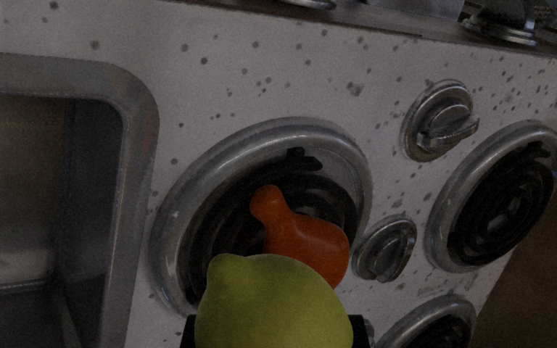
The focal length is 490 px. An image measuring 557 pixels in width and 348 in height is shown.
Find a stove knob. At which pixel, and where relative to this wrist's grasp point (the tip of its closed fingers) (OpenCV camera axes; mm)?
(442,133), offset (94, -69, 138)

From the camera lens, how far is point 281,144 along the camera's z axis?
0.766 ft

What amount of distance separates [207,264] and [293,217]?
0.187ft

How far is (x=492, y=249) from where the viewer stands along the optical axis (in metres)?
0.39

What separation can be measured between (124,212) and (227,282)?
12.1 centimetres

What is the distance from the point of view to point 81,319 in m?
0.27

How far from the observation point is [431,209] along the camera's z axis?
0.35 metres

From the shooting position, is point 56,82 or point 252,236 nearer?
point 56,82

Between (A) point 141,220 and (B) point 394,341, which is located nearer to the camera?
(A) point 141,220

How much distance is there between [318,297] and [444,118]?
196mm

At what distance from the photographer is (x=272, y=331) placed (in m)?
0.11

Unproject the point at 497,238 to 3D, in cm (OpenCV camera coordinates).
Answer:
(17.0, 5.0, 38.2)

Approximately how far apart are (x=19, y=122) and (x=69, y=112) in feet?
0.08

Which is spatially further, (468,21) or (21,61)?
(468,21)

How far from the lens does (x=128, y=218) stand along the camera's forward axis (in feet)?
0.74

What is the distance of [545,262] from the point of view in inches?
16.86

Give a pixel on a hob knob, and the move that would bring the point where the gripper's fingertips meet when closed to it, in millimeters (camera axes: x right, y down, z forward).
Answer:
[381, 264], offset (70, 15, 187)

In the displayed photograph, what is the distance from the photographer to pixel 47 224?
0.28 metres

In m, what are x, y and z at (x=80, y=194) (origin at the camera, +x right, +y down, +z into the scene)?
(-0.102, 0.011, 0.256)
